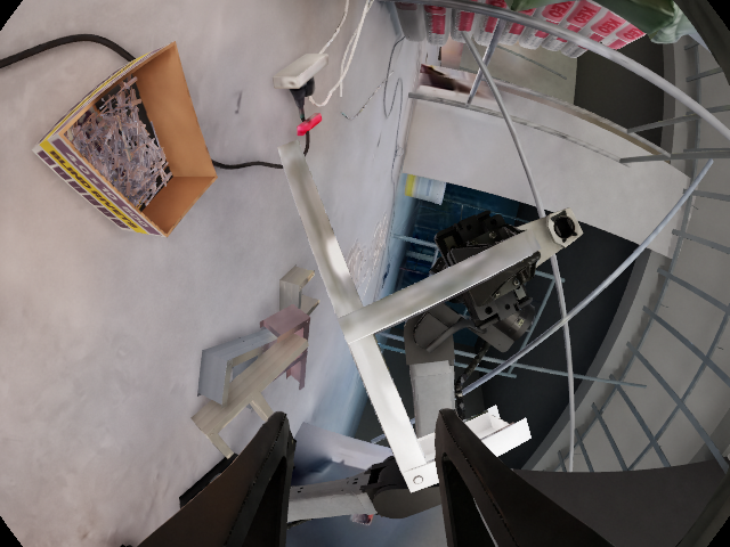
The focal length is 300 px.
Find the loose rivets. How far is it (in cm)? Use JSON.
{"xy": [138, 166], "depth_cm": 19.2}
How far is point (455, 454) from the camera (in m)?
0.069
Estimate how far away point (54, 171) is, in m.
0.133
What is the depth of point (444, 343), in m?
0.332
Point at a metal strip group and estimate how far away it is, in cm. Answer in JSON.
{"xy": [294, 323], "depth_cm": 52.8}
